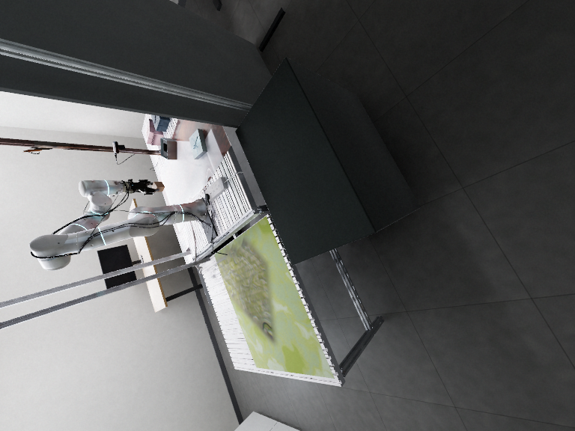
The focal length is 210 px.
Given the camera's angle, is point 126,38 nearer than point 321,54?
Yes

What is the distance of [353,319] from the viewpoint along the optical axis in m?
1.721

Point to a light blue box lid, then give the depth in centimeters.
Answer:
(196, 141), 140.9 centimeters

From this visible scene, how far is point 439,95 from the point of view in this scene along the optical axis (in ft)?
3.728

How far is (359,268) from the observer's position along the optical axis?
1617mm

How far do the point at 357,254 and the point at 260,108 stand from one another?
1.181 meters

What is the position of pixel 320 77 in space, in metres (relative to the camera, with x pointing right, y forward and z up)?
(0.172, 1.110, 0.714)

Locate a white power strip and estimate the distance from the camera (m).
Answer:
[212, 191], 1.374 m

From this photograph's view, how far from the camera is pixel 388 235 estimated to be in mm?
1428

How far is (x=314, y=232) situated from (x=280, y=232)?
22.5 centimetres

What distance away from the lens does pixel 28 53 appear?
2.134ft

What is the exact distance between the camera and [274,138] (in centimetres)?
105.4

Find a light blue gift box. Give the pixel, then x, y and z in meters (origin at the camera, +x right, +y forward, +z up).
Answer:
(171, 147), at (-0.906, 1.682, 0.530)

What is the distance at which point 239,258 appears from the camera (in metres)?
1.522

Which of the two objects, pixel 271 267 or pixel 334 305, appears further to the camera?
pixel 334 305

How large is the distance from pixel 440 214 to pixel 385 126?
617 mm

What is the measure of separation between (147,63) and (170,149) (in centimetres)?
68.0

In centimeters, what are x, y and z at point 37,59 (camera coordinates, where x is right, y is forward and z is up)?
(-78.8, 67.6, 49.1)

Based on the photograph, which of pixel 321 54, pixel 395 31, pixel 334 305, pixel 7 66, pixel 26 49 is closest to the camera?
pixel 26 49

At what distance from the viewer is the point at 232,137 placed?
2.442 metres
